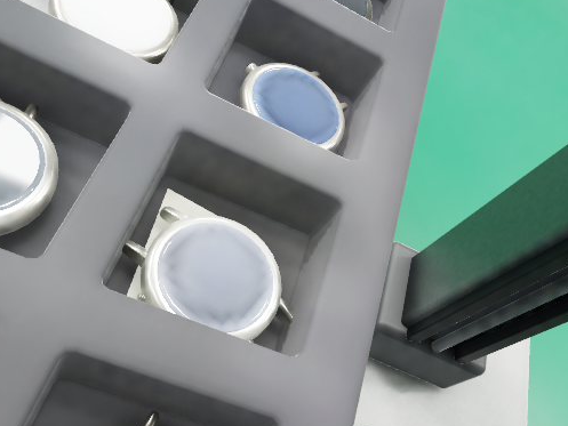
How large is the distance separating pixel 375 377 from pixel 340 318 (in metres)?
0.586

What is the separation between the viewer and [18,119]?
165mm

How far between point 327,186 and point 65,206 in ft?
0.254

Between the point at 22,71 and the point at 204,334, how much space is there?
9.0 cm

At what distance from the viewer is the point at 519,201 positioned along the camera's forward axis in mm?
544

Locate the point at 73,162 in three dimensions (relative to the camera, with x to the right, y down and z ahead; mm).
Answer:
(-63, -15, 180)

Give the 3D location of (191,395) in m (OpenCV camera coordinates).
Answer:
(-0.022, 0.044, 0.138)

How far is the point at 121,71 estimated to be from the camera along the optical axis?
6.75 inches

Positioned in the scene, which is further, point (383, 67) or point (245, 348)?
point (383, 67)

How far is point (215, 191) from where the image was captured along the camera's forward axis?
19.3cm

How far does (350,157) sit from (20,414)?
128 millimetres

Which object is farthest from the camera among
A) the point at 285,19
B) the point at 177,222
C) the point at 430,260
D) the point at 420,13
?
the point at 430,260

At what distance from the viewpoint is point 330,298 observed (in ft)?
0.531

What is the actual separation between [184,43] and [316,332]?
0.098m

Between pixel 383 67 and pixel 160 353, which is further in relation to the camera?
pixel 383 67

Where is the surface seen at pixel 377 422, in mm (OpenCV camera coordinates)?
(114, 254, 682)

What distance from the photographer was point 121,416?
0.150m

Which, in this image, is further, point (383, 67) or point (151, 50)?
point (383, 67)

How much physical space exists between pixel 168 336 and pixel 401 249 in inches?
23.63

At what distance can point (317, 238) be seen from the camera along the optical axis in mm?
193

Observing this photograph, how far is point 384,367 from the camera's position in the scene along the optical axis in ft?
2.369

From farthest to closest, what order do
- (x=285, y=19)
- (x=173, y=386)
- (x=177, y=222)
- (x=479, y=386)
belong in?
(x=479, y=386)
(x=285, y=19)
(x=177, y=222)
(x=173, y=386)

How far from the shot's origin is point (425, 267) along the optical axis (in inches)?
26.16
